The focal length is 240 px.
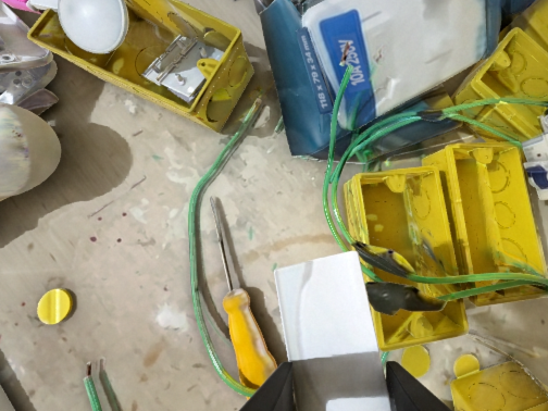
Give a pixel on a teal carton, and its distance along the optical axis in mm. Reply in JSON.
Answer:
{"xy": [288, 71], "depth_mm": 155}

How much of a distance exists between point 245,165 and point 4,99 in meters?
0.17

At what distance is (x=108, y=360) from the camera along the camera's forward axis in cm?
20.6

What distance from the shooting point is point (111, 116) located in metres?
0.21

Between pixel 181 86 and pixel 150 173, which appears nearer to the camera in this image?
pixel 181 86

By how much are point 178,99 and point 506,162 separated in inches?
9.89

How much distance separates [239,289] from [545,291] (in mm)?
201

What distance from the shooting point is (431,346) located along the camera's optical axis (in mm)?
176

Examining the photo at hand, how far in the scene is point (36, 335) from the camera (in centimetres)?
21.1

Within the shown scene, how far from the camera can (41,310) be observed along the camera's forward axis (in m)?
0.21

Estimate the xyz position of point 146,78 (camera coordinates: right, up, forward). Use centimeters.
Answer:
(-9.1, 10.1, 20.4)

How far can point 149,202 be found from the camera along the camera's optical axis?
0.20m

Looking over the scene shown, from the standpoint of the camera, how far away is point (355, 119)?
149mm

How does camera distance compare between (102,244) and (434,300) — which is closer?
(434,300)

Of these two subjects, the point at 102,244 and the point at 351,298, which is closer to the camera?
the point at 351,298

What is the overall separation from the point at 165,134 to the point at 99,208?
68mm

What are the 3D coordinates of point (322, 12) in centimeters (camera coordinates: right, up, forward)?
(2.9, 11.1, 12.2)

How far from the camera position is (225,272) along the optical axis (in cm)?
18.8

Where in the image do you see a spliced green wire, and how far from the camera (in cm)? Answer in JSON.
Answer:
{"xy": [403, 299], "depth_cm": 12.1}
